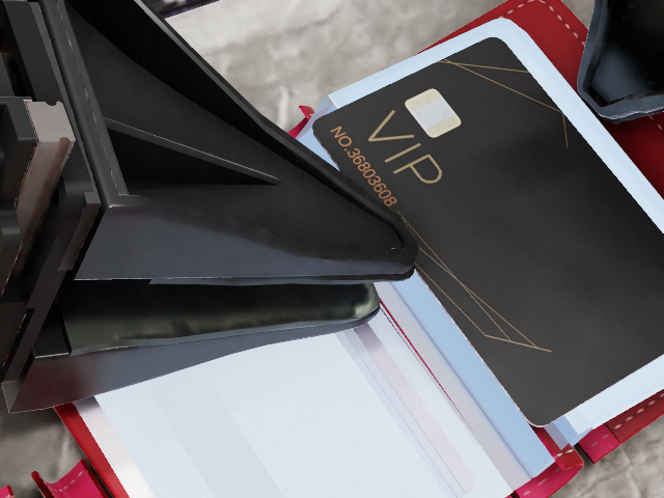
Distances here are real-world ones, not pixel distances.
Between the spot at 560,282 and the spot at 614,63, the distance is 5.6 cm.
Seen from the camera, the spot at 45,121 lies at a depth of 26.0 cm.
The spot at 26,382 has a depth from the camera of 30.6 cm.
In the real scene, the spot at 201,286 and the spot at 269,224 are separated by 2.3 cm, point to point.
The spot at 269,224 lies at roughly 31.1 cm from the camera.
